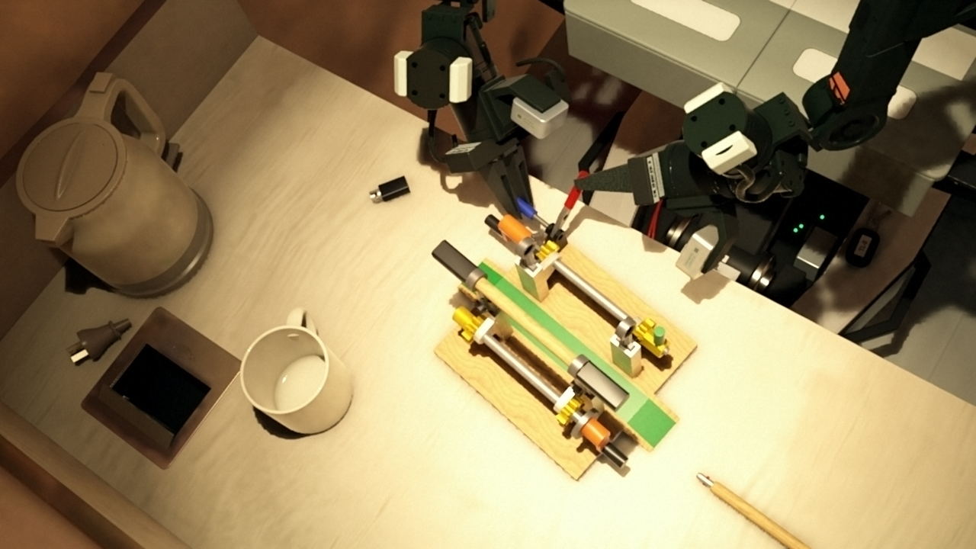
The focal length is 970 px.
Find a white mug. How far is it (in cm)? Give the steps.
Pixel: (287, 381)
Endpoints: (263, 333), (326, 428)
Size in the image = √((326 - 263)² + (428 - 333)²) = 114 px
Actual size ≈ 11.9 cm
Depth = focal length · actual size / size in the image = 970 · 11.9 / 114 = 101.3 cm
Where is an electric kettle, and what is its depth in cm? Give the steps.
Pixel: (129, 246)
Endpoints: (48, 128), (190, 262)
Size in the image = √((190 - 48)² + (262 - 128)²) = 195 px
Actual size ≈ 20.1 cm
Depth = focal length · actual size / size in the image = 970 · 20.1 / 195 = 100.0 cm
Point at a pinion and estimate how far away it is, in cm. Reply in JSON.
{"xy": [646, 338], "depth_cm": 91.7}
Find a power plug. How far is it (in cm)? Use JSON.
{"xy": [90, 341], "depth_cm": 105.6}
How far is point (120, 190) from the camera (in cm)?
95.7
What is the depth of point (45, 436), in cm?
104.4
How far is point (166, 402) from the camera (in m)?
1.114
